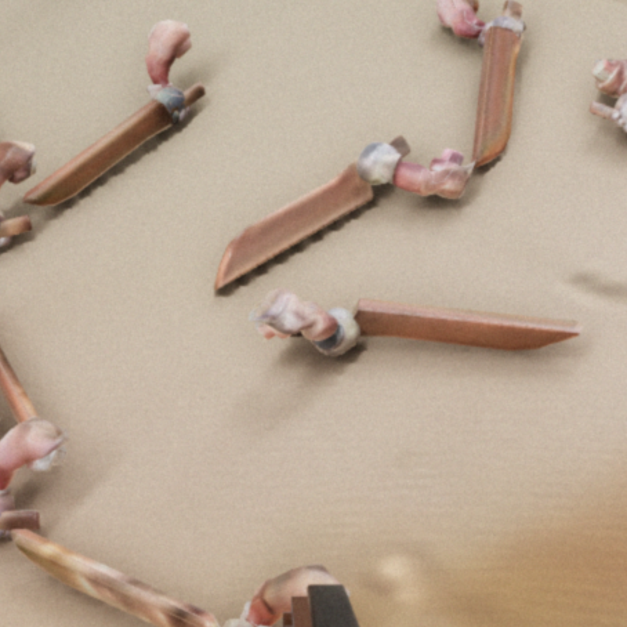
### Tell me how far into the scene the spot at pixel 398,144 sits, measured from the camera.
38.3 centimetres

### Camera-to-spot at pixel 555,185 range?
38.4 centimetres

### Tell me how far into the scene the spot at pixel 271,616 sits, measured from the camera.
28.9 centimetres

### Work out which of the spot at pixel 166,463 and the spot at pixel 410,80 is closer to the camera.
the spot at pixel 166,463

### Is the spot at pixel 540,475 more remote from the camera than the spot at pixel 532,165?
nope

